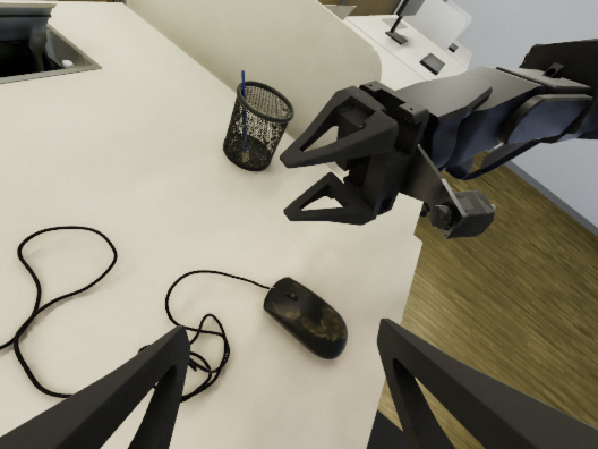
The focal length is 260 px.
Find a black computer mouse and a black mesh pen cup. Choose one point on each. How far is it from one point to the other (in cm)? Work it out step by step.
Black computer mouse: at (324, 337), depth ≈ 28.5 cm
Black mesh pen cup: at (230, 150), depth ≈ 40.7 cm
Difference across the image ≈ 28.4 cm
Depth difference = 40.7 − 28.5 = 12.2 cm
Distance = √(difference across the image² + depth difference²) = √(28.4² + 12.2²) = 30.9 cm
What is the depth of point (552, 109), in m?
0.249
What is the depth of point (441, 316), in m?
1.682
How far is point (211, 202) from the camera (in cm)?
36.0
